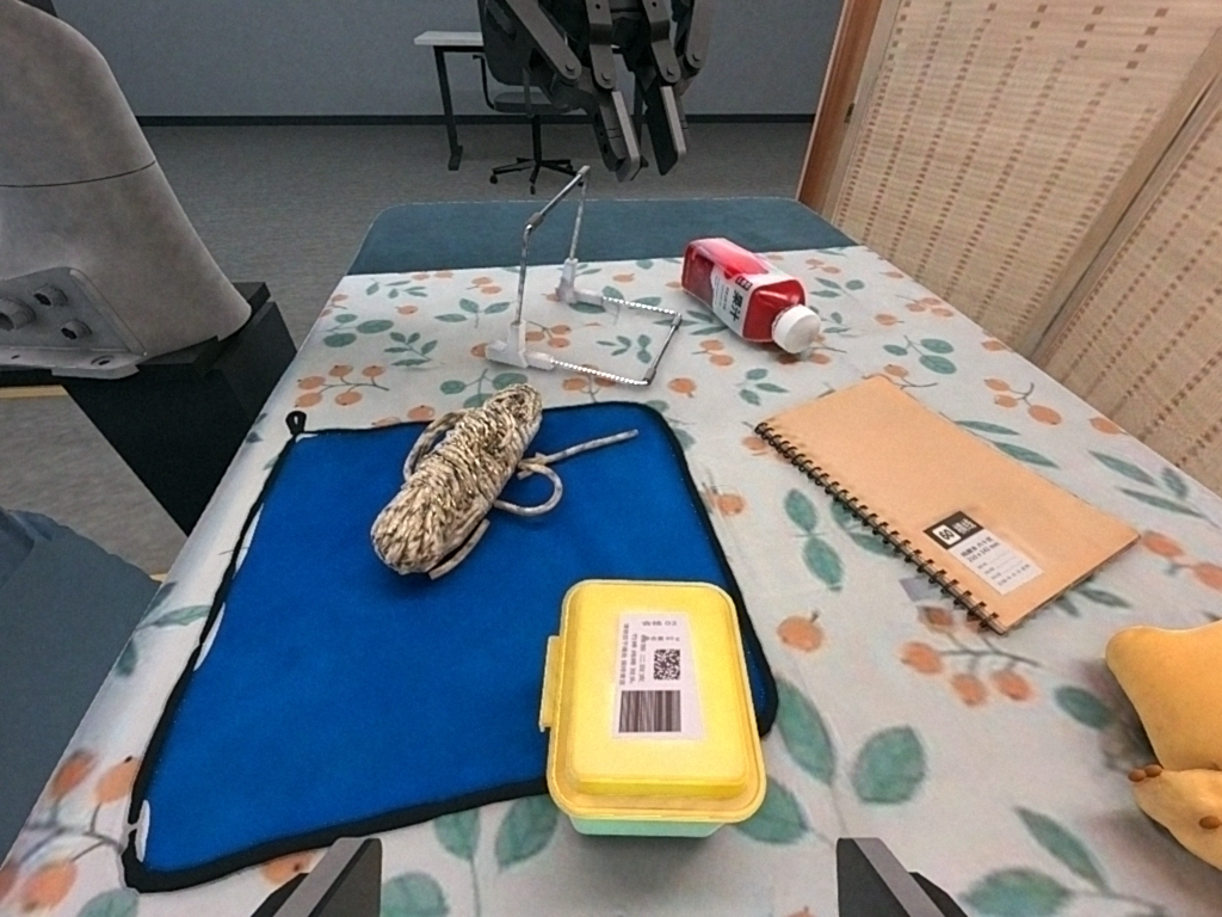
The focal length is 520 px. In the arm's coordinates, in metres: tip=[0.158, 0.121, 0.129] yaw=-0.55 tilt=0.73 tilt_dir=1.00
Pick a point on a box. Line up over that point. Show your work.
Box: pixel (613, 688)
Where the gripper would land: below the picture
Error right in the picture ≈ 0.003 m
Error up in the picture ≈ 0.062 m
Picture right, in the arm's axes = (cos(yaw), sin(yaw)) = (cos(-0.55), sin(-0.55)) = (0.853, -0.523)
Picture up, in the arm's axes = (-sin(yaw), cos(yaw)) = (0.523, 0.853)
Move = error right × picture right + error up × picture up = 0.003 × (0.853, -0.523) + 0.062 × (0.523, 0.853) = (0.035, 0.051) m
Target = tip + move = (0.158, 0.121) + (0.035, 0.051) = (0.193, 0.172) m
Length of the move = √(0.035² + 0.051²) = 0.062 m
Lined up already (within 0.02 m)? 0.062 ≥ 0.02, so no
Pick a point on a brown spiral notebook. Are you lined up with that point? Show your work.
Brown spiral notebook: pixel (954, 477)
Where the gripper would land: below the picture
Error right in the picture ≈ 0.252 m
Error up in the picture ≈ 0.249 m
Picture right, in the arm's axes = (cos(yaw), sin(yaw)) = (cos(-0.55), sin(-0.55)) = (0.853, -0.523)
Picture up, in the arm's axes = (-sin(yaw), cos(yaw)) = (0.523, 0.853)
Move = error right × picture right + error up × picture up = 0.252 × (0.853, -0.523) + 0.249 × (0.523, 0.853) = (0.345, 0.081) m
Target = tip + move = (0.158, 0.121) + (0.345, 0.081) = (0.503, 0.202) m
Length of the move = √(0.345² + 0.081²) = 0.354 m
Lined up (within 0.02 m)? 0.354 ≥ 0.02, so no
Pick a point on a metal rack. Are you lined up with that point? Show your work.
Metal rack: pixel (493, 350)
Where the gripper would land: below the picture
Error right in the picture ≈ -0.108 m
Error up in the picture ≈ 0.404 m
Picture right, in the arm's axes = (cos(yaw), sin(yaw)) = (cos(-0.55), sin(-0.55)) = (0.853, -0.523)
Picture up, in the arm's axes = (-sin(yaw), cos(yaw)) = (0.523, 0.853)
Move = error right × picture right + error up × picture up = -0.108 × (0.853, -0.523) + 0.404 × (0.523, 0.853) = (0.119, 0.401) m
Target = tip + move = (0.158, 0.121) + (0.119, 0.401) = (0.277, 0.522) m
Length of the move = √(0.119² + 0.401²) = 0.418 m
Lined up (within 0.02 m)? 0.418 ≥ 0.02, so no
